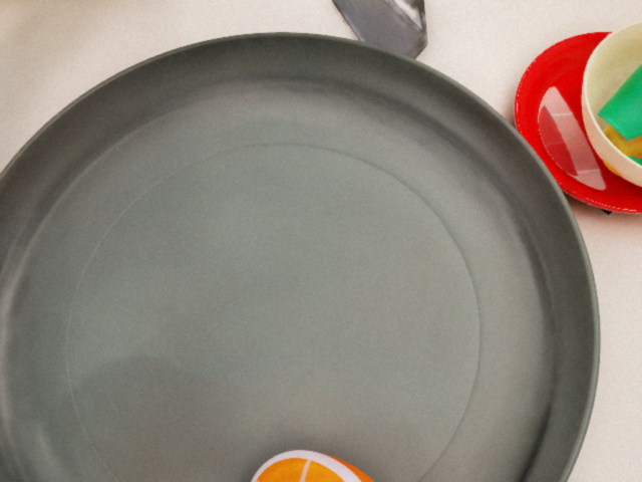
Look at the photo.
The actual distance between the spot at x=165, y=186 and the spot at x=196, y=313 is close to 63 mm.
The spot at x=551, y=313 appears at a camera distance of 310 mm.
Relative to the camera, the spot at x=196, y=313 sits at a depth of 320 mm.
Judging by eye, the spot at x=484, y=254 is 325 mm from the camera.
